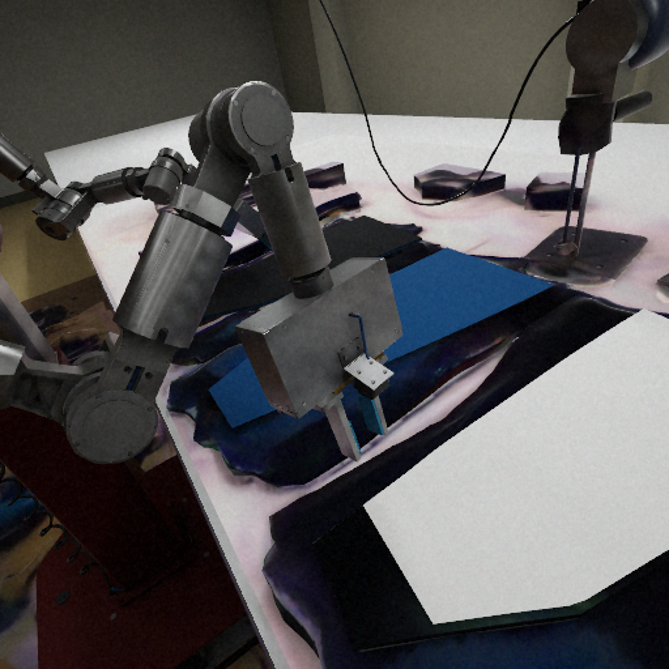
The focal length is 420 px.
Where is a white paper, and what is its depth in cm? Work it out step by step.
Position in the image: (523, 474)
Edge pixels: (506, 400), (617, 580)
Size in pixels = sqrt((617 - 506)^2 + (580 - 400)^2) = 211 px
Real size ≈ 21.0 cm
Distance = focal length * real size / size in pixels = 420 * 21.0 / 211 = 41.8 cm
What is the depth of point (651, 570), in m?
0.354
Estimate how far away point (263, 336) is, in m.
0.312
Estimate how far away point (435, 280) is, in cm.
81.1
